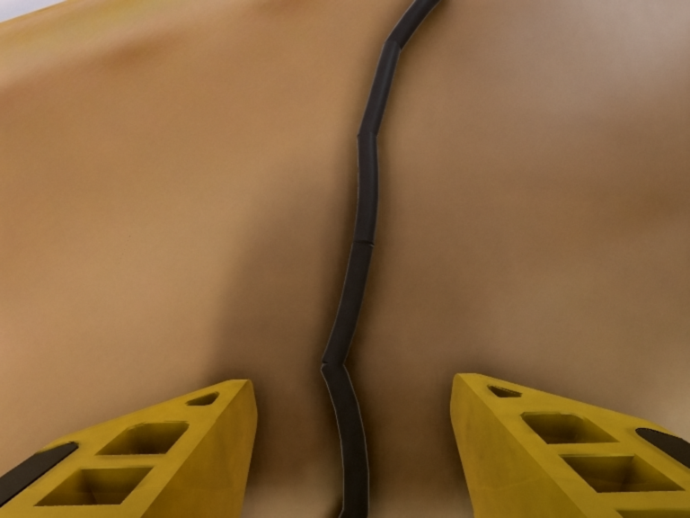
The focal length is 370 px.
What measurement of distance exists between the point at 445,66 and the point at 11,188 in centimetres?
14.8

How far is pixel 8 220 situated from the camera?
117 millimetres

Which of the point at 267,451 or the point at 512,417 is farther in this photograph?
the point at 267,451

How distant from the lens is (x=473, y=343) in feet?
0.35

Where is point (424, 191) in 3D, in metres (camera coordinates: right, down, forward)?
(0.025, -0.021, 0.118)

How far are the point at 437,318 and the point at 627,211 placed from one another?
68mm

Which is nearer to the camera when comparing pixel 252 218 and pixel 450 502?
pixel 450 502

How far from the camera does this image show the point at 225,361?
105mm

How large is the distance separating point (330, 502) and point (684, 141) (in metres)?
0.15

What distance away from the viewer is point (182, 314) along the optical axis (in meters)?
0.11

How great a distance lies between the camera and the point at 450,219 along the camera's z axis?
0.12 m

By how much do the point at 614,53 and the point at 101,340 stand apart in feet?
0.62

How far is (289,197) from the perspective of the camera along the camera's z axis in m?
0.12

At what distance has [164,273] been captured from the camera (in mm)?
112

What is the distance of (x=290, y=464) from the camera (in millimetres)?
98

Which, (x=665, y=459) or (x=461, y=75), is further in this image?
(x=461, y=75)

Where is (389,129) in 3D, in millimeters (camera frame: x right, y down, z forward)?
(15, -42, 123)
